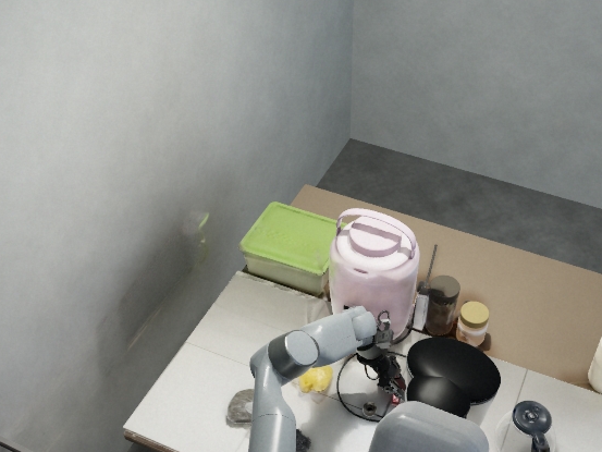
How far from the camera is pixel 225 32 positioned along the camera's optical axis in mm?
2675

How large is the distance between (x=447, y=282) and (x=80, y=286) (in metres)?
1.07

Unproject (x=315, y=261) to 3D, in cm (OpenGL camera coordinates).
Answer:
(4.2, -10.6, -229.6)

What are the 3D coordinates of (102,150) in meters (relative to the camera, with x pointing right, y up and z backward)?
(-0.559, 0.212, -2.239)

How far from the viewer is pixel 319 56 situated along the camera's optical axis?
350.2 centimetres

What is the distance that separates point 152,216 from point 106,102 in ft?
1.68

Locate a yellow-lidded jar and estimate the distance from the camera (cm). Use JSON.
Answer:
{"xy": [478, 336], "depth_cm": 215.1}

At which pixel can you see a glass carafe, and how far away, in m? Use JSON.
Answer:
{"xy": [537, 439], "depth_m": 1.821}

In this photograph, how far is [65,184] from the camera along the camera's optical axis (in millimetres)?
2133

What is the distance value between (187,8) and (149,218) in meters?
0.68

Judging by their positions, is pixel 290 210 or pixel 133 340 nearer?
pixel 290 210

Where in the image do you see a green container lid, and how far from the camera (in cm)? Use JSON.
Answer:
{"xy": [275, 229], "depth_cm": 239.9}

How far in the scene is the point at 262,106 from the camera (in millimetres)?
3115

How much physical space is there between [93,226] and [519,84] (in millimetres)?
2153

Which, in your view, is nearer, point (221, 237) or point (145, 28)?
point (145, 28)

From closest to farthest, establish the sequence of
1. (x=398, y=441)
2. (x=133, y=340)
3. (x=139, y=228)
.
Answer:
(x=398, y=441), (x=139, y=228), (x=133, y=340)

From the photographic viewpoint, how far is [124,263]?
2520mm

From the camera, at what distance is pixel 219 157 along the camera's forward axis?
9.523ft

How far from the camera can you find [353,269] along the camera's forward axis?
2.00 metres

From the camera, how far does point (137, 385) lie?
284.4 centimetres
